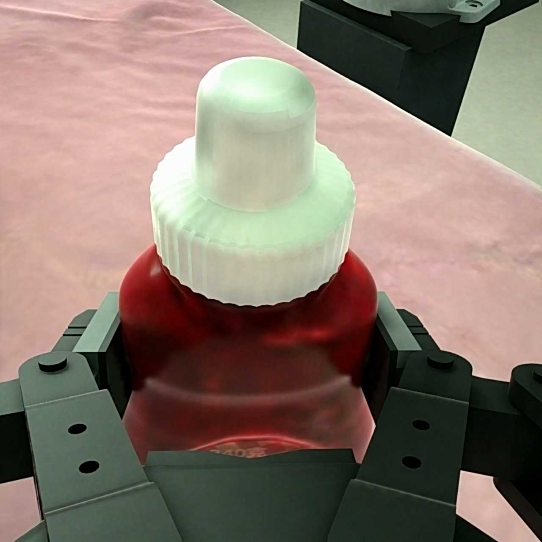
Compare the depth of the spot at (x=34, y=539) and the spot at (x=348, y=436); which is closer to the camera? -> The spot at (x=34, y=539)
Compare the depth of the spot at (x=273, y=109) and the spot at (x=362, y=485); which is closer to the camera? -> The spot at (x=362, y=485)
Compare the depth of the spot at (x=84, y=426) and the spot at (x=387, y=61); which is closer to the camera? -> The spot at (x=84, y=426)
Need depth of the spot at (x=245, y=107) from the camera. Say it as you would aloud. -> Eighty-eight millimetres
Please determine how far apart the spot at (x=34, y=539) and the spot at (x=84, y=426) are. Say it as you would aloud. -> Sixteen millimetres
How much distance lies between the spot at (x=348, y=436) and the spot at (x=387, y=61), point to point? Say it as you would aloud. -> Four hundred eighty-one millimetres
